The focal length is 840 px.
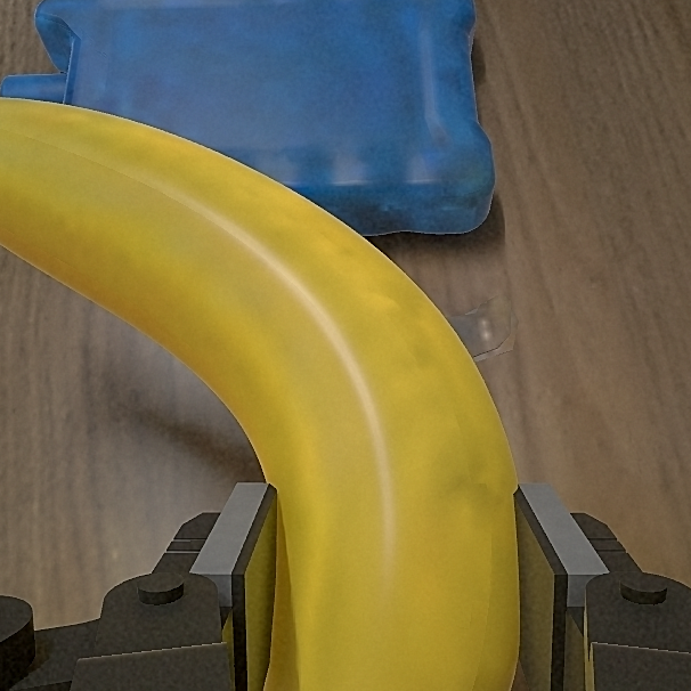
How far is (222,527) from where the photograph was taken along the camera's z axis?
0.11 meters

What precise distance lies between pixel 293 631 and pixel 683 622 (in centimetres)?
5.5

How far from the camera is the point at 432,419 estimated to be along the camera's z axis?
12.2 cm

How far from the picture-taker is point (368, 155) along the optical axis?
23.0 centimetres

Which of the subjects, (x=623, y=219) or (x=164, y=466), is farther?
(x=623, y=219)

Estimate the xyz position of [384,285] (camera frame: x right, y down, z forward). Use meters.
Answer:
(0.006, -0.010, 0.135)

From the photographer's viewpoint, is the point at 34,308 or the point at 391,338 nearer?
the point at 391,338

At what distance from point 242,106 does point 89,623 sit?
0.571 ft

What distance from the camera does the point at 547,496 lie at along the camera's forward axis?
0.405 ft

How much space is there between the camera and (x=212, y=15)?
0.834ft

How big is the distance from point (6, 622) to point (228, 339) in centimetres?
5.9

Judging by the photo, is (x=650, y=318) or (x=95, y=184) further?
(x=650, y=318)

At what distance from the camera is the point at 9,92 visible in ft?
0.81

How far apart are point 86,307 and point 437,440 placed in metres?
0.15

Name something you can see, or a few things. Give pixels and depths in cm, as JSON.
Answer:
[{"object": "yellow banana", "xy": [362, 472], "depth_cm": 11.8}]

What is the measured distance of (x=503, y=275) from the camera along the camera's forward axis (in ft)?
0.78

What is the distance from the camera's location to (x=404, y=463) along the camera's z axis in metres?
0.12

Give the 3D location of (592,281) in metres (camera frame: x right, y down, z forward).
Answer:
(0.071, -0.018, 0.237)
